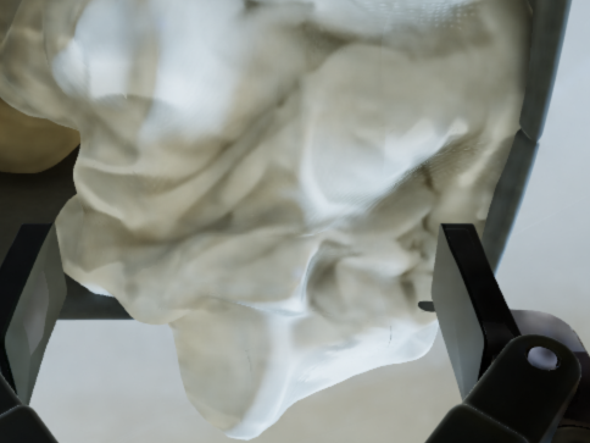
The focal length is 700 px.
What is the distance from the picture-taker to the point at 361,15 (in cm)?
21.7

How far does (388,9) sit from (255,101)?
51 mm

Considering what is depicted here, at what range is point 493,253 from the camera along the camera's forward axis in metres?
0.253

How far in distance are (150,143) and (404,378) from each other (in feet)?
1.034

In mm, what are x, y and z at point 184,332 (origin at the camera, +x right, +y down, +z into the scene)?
(-38, 38, 241)

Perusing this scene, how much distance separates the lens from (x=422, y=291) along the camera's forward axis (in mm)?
268

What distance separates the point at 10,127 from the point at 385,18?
163 mm

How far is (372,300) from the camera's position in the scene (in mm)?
252

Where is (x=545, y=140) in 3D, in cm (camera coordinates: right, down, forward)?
(13.4, -4.3, 37.9)

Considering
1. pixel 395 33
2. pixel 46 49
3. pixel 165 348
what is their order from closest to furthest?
pixel 46 49 < pixel 395 33 < pixel 165 348

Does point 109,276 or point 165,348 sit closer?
point 109,276

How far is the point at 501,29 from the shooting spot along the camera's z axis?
22.0 centimetres

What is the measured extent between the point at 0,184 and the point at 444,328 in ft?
0.787

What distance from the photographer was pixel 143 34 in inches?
7.57

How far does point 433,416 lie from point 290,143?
1.097ft

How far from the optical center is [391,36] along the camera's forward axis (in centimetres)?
22.4

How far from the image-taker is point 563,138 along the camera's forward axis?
379 millimetres

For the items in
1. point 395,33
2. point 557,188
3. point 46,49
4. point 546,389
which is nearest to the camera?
point 546,389

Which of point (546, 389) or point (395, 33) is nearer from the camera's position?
point (546, 389)

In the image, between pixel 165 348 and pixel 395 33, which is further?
pixel 165 348

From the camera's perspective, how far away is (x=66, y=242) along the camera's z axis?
10.05 inches

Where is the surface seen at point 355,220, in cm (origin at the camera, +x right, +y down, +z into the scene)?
(2.2, -0.1, 25.5)

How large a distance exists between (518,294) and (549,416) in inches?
13.59
